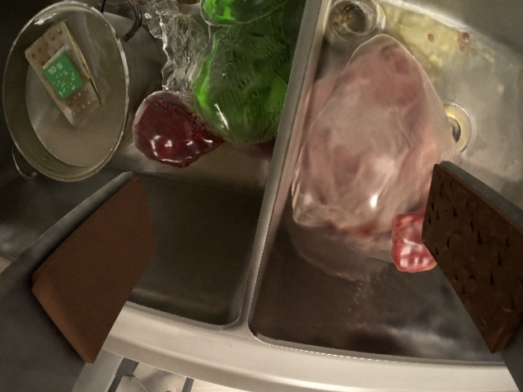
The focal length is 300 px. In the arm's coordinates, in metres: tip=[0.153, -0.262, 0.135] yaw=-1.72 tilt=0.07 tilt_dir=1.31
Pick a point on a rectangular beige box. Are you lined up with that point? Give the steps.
Rectangular beige box: pixel (63, 33)
Where the gripper would land: (301, 112)
Offset right in the image ≈ -0.299 m
Offset up in the image ≈ 0.142 m
Image right, in the arm's axes = (cos(yaw), sin(yaw)) = (cos(-1.72), sin(-1.72)) = (-0.149, -0.989)
Image up, in the arm's axes = (-sin(yaw), cos(yaw)) = (0.989, -0.149)
Move = offset right × image right + offset up × image up = -0.299 × (-0.149, -0.989) + 0.142 × (0.989, -0.149) = (0.185, 0.275) m
Target = tip + move = (0.153, -0.262) + (0.185, 0.275) = (0.338, 0.013) m
Length of the move = √(0.185² + 0.275²) = 0.331 m
Lined up (within 0.02 m)? 0.331 ≥ 0.02, so no
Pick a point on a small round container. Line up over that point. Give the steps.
Small round container: pixel (347, 21)
Where the gripper would land: (301, 112)
Offset right in the image ≈ 0.065 m
Offset up in the image ≈ 0.116 m
Image right, in the arm's axes = (cos(yaw), sin(yaw)) = (cos(-1.72), sin(-1.72)) = (-0.149, -0.989)
Image up, in the arm's axes = (-sin(yaw), cos(yaw)) = (0.989, -0.149)
Move = offset right × image right + offset up × image up = 0.065 × (-0.149, -0.989) + 0.116 × (0.989, -0.149) = (0.105, -0.082) m
Target = tip + move = (0.153, -0.262) + (0.105, -0.082) = (0.258, -0.344) m
Length of the move = √(0.105² + (-0.082)²) = 0.133 m
Lined up already (within 0.02 m)? 0.133 ≥ 0.02, so no
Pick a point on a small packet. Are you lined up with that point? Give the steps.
Small packet: pixel (66, 81)
Where the gripper would land: (301, 112)
Offset right in the image ≈ -0.306 m
Offset up in the image ≈ 0.075 m
Image right, in the arm's axes = (cos(yaw), sin(yaw)) = (cos(-1.72), sin(-1.72)) = (-0.149, -0.989)
Image up, in the arm's axes = (-sin(yaw), cos(yaw)) = (0.989, -0.149)
Move = offset right × image right + offset up × image up = -0.306 × (-0.149, -0.989) + 0.075 × (0.989, -0.149) = (0.120, 0.291) m
Target = tip + move = (0.153, -0.262) + (0.120, 0.291) = (0.273, 0.029) m
Length of the move = √(0.120² + 0.291²) = 0.315 m
Lined up (within 0.02 m)? 0.315 ≥ 0.02, so no
